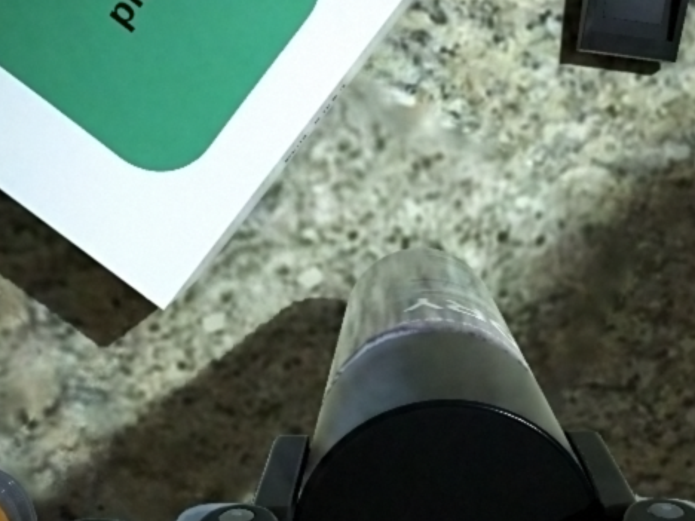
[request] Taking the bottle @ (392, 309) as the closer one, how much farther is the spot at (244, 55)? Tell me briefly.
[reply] 8.5 cm more distance.
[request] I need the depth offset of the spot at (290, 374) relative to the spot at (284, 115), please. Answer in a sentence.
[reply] It's 8.4 cm deeper.
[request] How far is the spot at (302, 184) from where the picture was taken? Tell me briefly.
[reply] About 38.0 cm from the camera.
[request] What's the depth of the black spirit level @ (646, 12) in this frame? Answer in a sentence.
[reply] It's about 35.6 cm away.
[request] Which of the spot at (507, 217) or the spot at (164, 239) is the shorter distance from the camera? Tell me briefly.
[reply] the spot at (164, 239)
